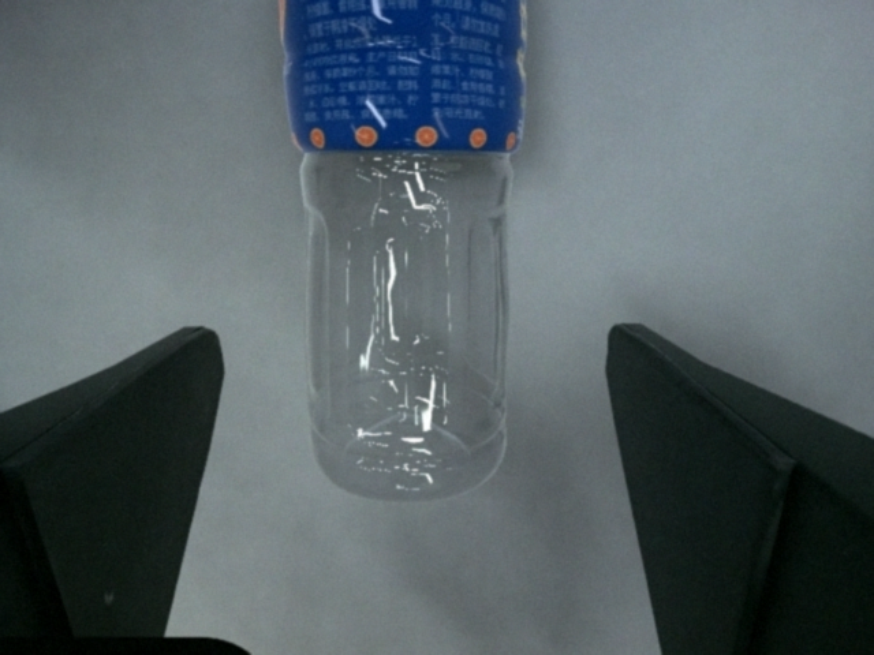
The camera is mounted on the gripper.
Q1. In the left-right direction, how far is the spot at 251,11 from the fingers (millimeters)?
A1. left: 54 mm

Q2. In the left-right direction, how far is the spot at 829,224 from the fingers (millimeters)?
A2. right: 144 mm

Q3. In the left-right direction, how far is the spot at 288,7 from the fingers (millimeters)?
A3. left: 30 mm

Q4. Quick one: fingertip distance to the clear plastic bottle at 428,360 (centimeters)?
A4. 2 cm

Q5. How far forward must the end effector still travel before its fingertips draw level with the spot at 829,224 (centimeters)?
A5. 8 cm

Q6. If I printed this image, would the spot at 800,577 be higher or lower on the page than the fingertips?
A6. lower

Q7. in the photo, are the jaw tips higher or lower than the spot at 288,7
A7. lower

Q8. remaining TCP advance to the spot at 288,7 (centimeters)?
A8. 3 cm

